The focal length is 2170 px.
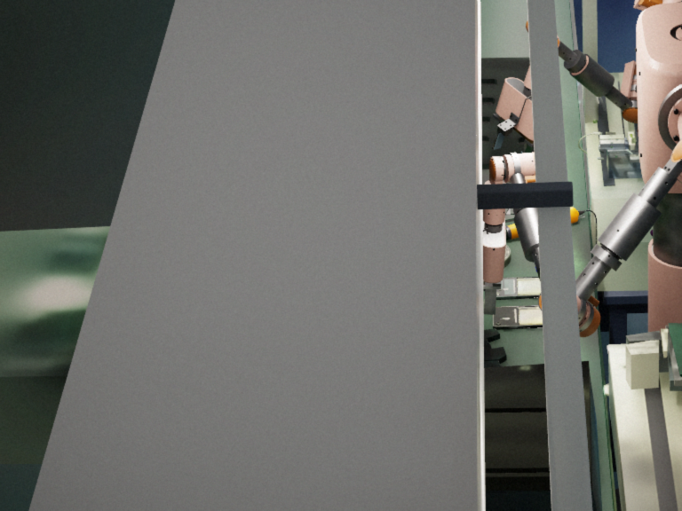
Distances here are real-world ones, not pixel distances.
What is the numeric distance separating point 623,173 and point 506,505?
1.38 m

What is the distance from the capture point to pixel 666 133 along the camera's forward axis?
13.835 ft

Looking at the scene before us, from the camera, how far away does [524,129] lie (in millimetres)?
4859

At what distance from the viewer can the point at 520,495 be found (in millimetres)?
3772

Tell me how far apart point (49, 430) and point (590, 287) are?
1.21m

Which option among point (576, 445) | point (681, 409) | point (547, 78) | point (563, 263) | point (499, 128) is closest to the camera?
point (576, 445)

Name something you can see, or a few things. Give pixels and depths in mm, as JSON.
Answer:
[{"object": "machine fixture", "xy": [628, 161], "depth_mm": 4952}]

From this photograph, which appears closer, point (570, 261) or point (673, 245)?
point (570, 261)

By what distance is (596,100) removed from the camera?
5.20 metres

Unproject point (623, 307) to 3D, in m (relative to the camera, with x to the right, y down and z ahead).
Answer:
(0.654, 0.120, 5.019)

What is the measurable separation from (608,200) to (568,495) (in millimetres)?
2289

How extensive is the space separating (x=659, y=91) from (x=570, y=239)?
3.462 ft

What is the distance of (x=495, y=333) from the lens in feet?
14.51

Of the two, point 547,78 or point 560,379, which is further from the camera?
point 547,78

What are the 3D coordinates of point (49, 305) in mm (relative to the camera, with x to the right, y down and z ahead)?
(-627, 108, 4663)

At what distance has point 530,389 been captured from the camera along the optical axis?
13.082 ft

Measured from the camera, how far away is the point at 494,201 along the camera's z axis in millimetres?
3325

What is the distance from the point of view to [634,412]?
3967 mm
